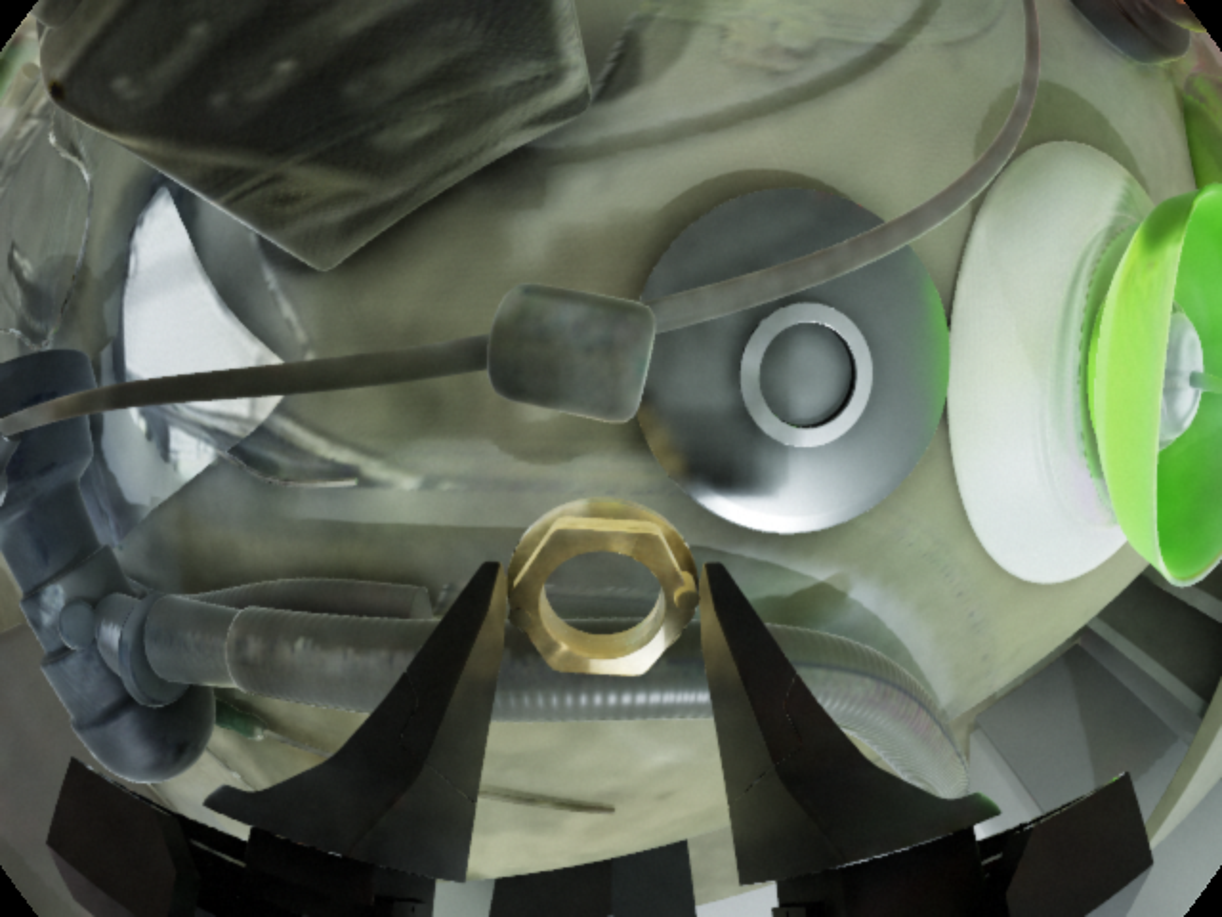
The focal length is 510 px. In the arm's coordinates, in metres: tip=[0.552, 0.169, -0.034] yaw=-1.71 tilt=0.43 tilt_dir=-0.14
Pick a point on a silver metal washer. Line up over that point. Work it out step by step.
Silver metal washer: pixel (755, 348)
Going straight down, the gripper lands at: (600, 486)
Gap right in the picture ≈ 0.047 m
Gap up in the picture ≈ 0.050 m
Picture right, in the arm's axes = (cos(yaw), sin(yaw)) = (cos(-1.71), sin(-1.71)) = (-0.139, -0.990)
Picture up, in the arm's axes = (-sin(yaw), cos(yaw)) = (0.990, -0.139)
Move = gap right × picture right + gap up × picture up = 0.047 × (-0.139, -0.990) + 0.050 × (0.990, -0.139) = (0.043, -0.053) m
Goal = tip + move = (0.552, 0.169) + (0.043, -0.053) = (0.595, 0.116) m
Distance to move = √(0.043² + (-0.053)²) = 0.068 m
Lined up before the move (within 0.02 m)? 0.068 ≥ 0.02, so no
